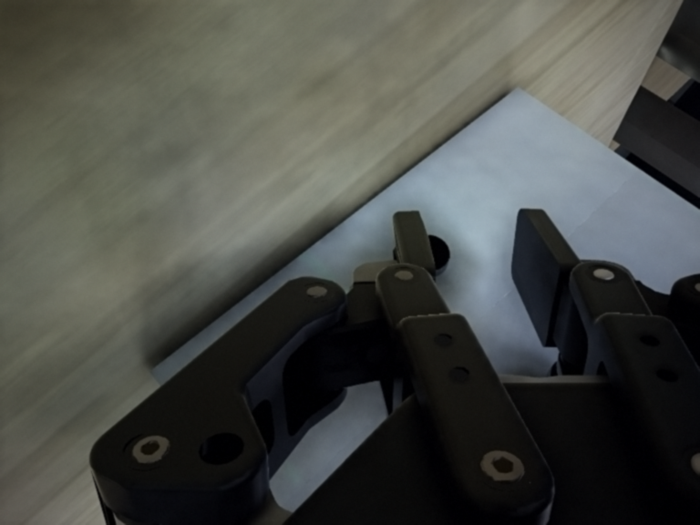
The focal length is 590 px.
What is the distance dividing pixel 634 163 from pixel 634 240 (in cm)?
67.9

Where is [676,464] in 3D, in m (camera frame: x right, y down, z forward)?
(0.040, 0.025, 0.072)

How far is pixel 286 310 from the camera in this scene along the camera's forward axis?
0.112 meters

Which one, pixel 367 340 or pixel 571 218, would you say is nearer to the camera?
pixel 367 340

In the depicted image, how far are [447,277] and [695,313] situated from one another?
0.079m

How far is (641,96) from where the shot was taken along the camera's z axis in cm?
69.2

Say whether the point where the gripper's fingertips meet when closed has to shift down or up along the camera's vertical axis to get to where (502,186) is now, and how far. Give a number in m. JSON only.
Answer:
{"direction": "up", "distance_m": 0.019}

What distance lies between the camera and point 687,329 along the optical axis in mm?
116

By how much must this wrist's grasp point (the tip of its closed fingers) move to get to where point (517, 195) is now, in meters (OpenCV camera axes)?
(0.022, -0.016, 0.030)

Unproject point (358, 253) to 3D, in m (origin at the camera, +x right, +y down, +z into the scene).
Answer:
(0.003, -0.003, 0.188)

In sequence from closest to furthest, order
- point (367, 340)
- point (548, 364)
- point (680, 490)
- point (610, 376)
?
point (680, 490)
point (610, 376)
point (367, 340)
point (548, 364)

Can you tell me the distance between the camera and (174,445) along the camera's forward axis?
8.2 cm

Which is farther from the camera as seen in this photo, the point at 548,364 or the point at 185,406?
the point at 548,364

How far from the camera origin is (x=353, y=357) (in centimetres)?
12.1

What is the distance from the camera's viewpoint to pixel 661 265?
18.5cm

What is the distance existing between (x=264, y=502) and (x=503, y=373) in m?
0.102

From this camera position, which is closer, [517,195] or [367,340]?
[367,340]

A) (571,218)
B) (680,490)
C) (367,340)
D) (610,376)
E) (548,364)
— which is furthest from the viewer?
(571,218)

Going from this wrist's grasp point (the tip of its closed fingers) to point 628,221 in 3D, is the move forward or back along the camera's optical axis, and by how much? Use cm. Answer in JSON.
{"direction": "forward", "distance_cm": 2.4}

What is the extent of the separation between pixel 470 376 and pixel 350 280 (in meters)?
0.099

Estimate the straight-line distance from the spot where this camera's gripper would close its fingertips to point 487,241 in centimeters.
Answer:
2.3

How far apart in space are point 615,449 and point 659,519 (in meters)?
0.012

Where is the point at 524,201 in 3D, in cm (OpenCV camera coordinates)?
(5.8, -2.0, 19.8)

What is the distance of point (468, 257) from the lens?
0.615ft

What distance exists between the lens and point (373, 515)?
0.074 metres

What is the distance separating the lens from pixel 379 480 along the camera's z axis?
0.078 m
